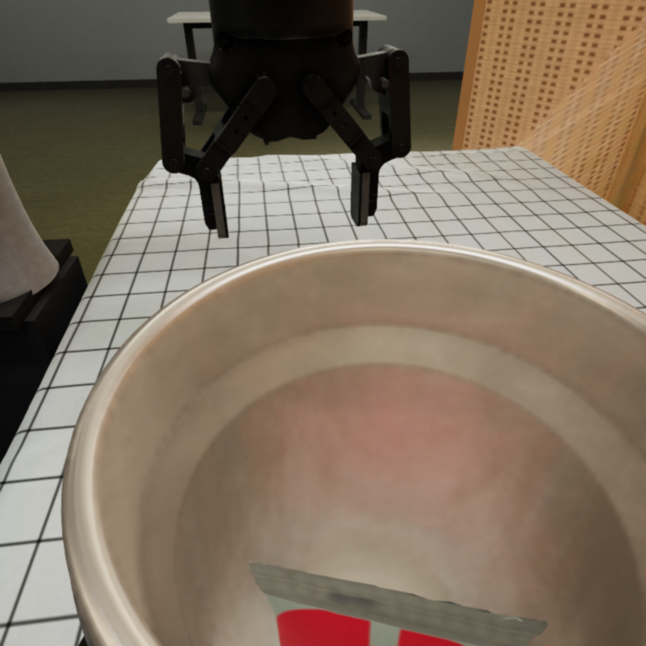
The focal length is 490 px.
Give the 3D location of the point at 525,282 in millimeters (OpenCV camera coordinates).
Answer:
(27, -5, 65)

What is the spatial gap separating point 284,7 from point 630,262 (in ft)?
1.732

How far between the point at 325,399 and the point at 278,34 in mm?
214

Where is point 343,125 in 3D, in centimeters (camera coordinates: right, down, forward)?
(1.2, -11.5, 28.5)

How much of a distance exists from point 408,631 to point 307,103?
266 millimetres

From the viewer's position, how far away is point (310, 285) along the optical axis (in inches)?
2.78

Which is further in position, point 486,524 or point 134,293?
point 134,293

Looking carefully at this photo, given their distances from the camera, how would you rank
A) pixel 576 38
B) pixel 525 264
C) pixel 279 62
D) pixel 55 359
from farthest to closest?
pixel 576 38, pixel 55 359, pixel 279 62, pixel 525 264

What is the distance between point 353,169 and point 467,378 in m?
0.267

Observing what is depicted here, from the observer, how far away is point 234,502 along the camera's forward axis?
78mm

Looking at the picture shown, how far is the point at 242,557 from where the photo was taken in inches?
3.43

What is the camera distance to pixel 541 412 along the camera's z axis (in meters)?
0.069

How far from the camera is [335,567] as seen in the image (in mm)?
117

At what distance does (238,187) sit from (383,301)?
755 mm

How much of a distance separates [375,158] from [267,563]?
0.254 m

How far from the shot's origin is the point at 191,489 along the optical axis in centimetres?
6.2

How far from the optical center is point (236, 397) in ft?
0.230

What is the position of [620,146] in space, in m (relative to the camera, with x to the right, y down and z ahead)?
(0.645, -0.382, 1.060)

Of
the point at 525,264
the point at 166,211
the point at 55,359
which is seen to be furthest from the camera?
the point at 166,211

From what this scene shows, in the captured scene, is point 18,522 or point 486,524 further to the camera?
point 18,522

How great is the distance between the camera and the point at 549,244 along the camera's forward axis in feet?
2.038

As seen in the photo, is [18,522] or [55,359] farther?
[55,359]

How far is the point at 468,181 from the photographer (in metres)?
0.809
